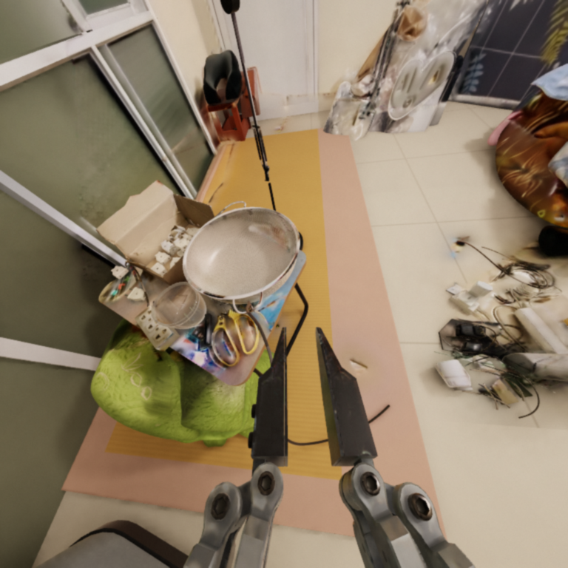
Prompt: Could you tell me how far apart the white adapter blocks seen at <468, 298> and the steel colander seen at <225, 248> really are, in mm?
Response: 877 millimeters

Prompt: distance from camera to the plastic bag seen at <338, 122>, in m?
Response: 1.510 meters

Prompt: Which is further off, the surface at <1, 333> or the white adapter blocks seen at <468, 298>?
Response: the white adapter blocks seen at <468, 298>

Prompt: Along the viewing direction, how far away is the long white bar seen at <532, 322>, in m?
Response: 0.661 meters

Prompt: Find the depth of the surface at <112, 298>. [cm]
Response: 56.4 centimeters

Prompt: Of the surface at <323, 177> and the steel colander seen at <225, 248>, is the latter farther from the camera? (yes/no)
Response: no

